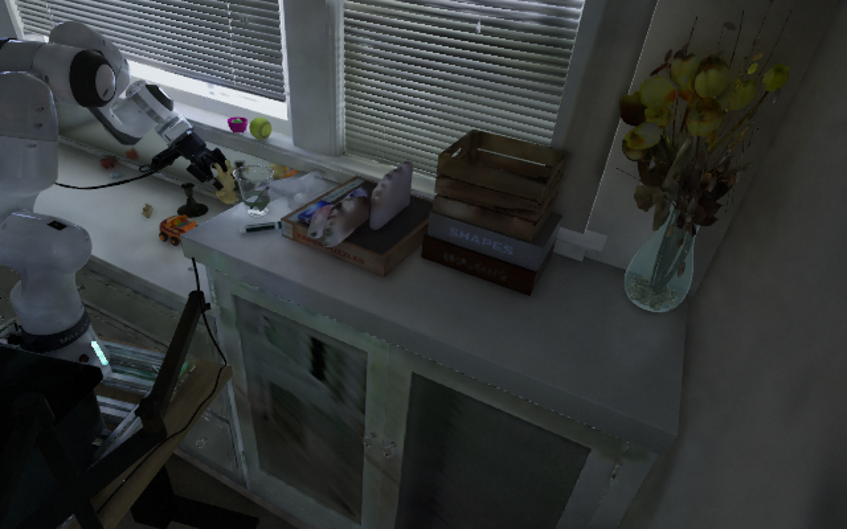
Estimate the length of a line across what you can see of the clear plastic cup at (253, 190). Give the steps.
Actual span ≈ 12.9 cm
Endpoints: (253, 165), (253, 216)
Apparent span = 216 − 165 = 51 px
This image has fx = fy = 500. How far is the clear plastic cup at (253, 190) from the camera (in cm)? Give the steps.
Distance from the camera = focal length × actual span ÷ apparent span = 500 × 12.9 ÷ 51 = 126.5 cm
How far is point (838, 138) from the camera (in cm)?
61.6
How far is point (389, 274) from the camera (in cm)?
112.1
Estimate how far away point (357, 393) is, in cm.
123.1
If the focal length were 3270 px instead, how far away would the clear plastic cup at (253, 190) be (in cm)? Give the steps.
Distance from the camera = focal length × actual span ÷ apparent span = 3270 × 12.9 ÷ 51 = 827.1 cm
